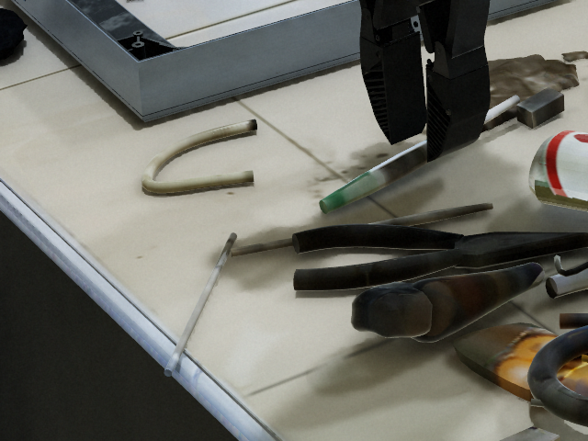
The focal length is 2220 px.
Question: How far is the point at 556,76 from where the picture was taken? Answer in metres. Just the number.
Answer: 1.36

Question: How far is the black needle nose pliers at pixel 502,248 from where the picture was taken? Answer in metres. Just the number.
Answer: 1.18

Question: How far is the beige tube at pixel 149,177 from where the picture was taken? Answer in metres. Just the number.
Answer: 1.28

Question: How far is the point at 150,377 from where the picture was taken? Answer in metres. Just the number.
Answer: 1.29

Question: How far is the point at 238,47 from where the picture was taken? Answer in metres. Just the number.
Answer: 1.36

Question: How far is the point at 565,74 from where the picture was taken? Answer in metres. Just the number.
Answer: 1.37

